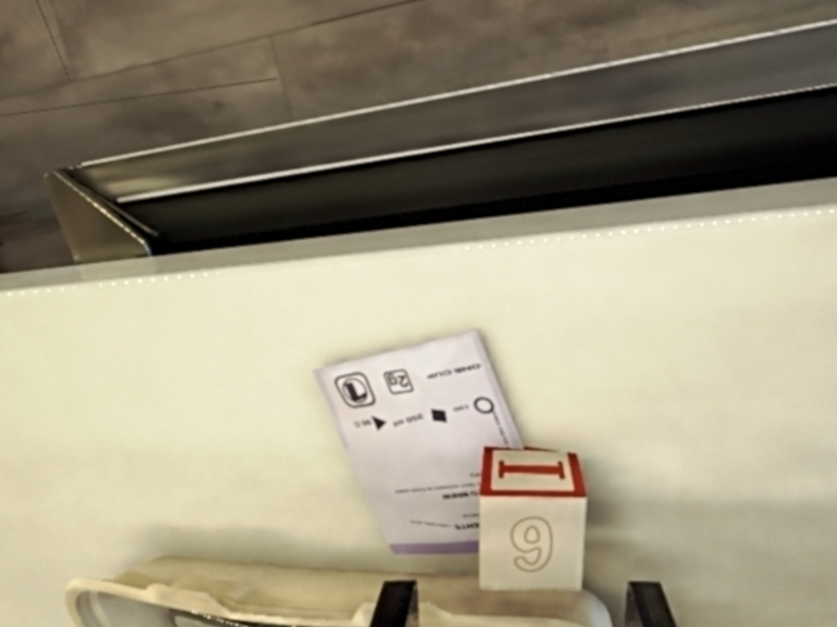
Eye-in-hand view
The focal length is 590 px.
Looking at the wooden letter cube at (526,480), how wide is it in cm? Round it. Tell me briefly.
Somewhere near 3 cm.

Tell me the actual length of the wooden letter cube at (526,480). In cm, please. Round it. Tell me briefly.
Best guess, 4 cm.

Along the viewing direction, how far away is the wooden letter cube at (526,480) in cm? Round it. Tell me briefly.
That's 17 cm.

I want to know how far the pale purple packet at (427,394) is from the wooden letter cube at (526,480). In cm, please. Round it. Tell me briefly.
Somewhere around 4 cm.

